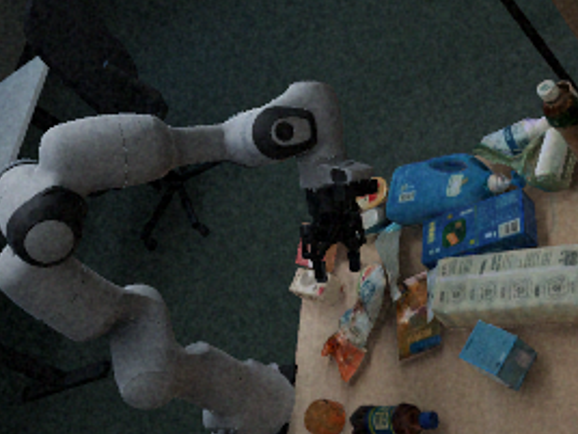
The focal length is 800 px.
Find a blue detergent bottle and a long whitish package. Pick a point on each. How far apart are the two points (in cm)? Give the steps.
Blue detergent bottle: pixel (408, 195), depth ≈ 155.3 cm
Long whitish package: pixel (572, 277), depth ≈ 123.4 cm
Gap across the image ≈ 26.4 cm
Depth gap = 155.3 - 123.4 = 31.9 cm
Distance = √(gap across the image² + depth gap²) = √(26.4² + 31.9²) = 41.4 cm
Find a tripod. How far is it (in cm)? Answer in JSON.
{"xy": [514, 9], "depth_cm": 133.6}
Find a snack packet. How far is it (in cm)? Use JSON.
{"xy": [413, 337], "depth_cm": 144.8}
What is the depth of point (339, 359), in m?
1.540
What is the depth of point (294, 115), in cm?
128.9
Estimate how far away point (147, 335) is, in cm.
134.5
